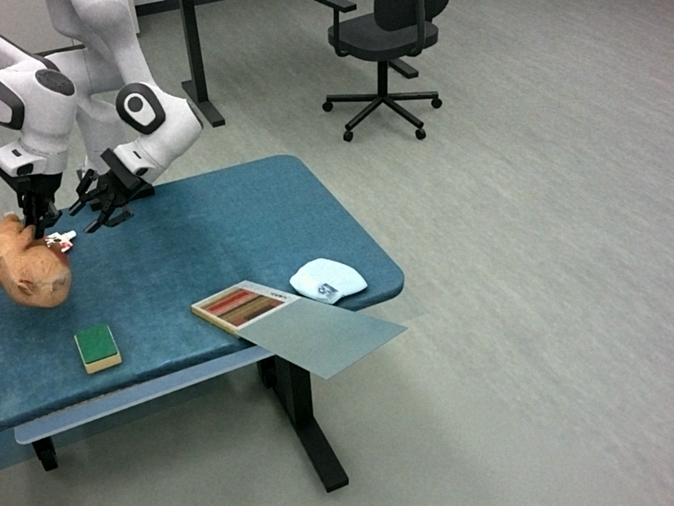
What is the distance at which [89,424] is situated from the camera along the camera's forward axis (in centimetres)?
231.4

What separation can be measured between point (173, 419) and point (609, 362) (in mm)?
1439

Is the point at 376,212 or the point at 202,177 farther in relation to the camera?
the point at 376,212

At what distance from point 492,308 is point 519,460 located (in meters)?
0.67

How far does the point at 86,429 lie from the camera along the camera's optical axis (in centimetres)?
230.1

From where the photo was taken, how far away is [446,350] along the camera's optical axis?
2.52m

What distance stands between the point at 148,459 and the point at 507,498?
105.2cm

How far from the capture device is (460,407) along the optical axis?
2.32 m

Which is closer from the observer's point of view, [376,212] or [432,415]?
[432,415]

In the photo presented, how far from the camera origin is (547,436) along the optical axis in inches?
87.38

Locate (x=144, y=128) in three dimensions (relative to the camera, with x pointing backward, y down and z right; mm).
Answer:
(-1496, -253, -394)

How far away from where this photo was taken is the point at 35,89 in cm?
127.6

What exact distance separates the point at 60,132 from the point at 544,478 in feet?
5.22

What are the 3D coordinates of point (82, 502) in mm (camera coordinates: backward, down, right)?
(-2086, 713, -727)

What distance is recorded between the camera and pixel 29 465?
7.204 feet

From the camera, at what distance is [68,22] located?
65.91 inches

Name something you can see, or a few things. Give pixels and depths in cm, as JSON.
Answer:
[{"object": "striped red-brown box", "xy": [249, 316], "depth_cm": 155.0}, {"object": "plush capybara", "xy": [48, 285], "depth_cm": 144.6}]

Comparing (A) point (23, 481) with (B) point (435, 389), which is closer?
(A) point (23, 481)
